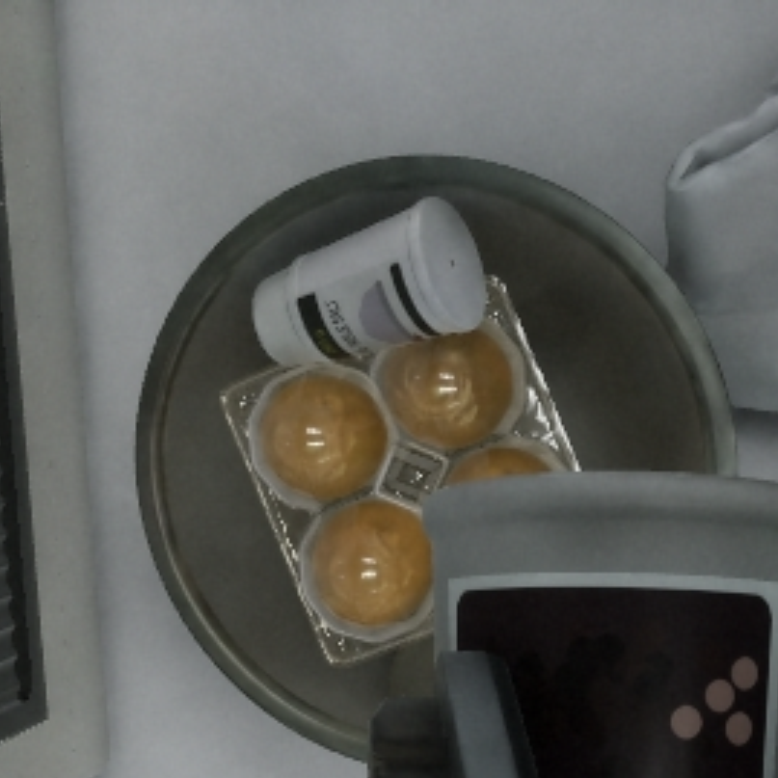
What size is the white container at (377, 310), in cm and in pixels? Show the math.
Physical span ≈ 7.6 cm
Opposite edges: (252, 310), (479, 257)
Span in pixels = √((479 − 252)² + (310 − 257)²) = 233 px
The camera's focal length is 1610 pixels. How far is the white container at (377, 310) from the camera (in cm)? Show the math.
Distance from the camera = focal length × physical span / span in pixels = 1610 × 7.6 / 233 = 52.5 cm
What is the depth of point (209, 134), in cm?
60.6
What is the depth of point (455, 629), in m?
0.17
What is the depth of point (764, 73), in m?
0.54
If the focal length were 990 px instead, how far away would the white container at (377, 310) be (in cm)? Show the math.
Distance from the camera = focal length × physical span / span in pixels = 990 × 7.6 / 233 = 32.3 cm
